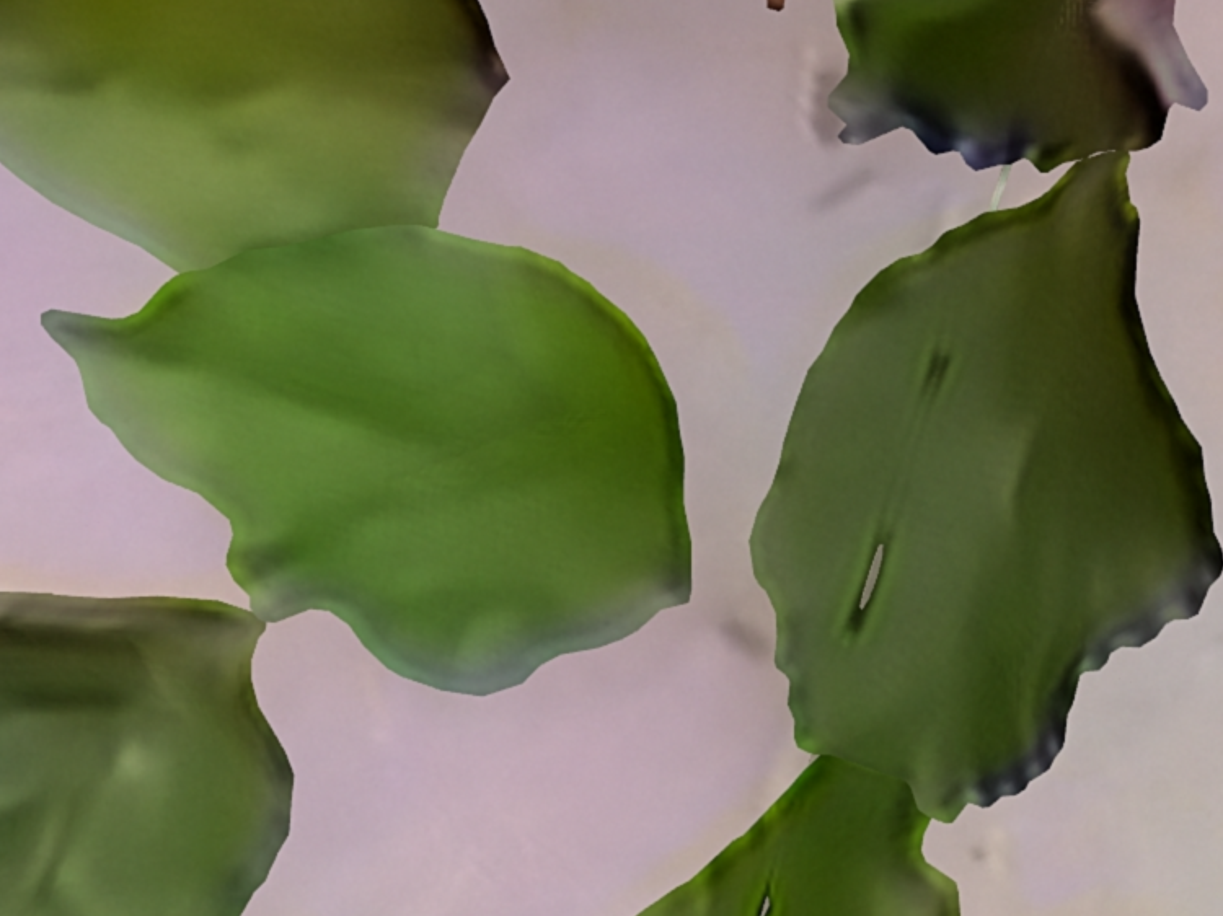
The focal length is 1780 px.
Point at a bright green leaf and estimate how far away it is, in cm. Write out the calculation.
Pixel: (413, 395)
Edges: (320, 238), (459, 692)
Span in the image = √((459 - 320)² + (692 - 238)²) = 475 px
True span ≈ 5.9 cm
Depth = focal length · true span / span in the image = 1780 · 5.9 / 475 = 22.1 cm
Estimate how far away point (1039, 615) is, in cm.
20.3
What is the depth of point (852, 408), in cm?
23.2
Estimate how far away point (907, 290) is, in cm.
22.7
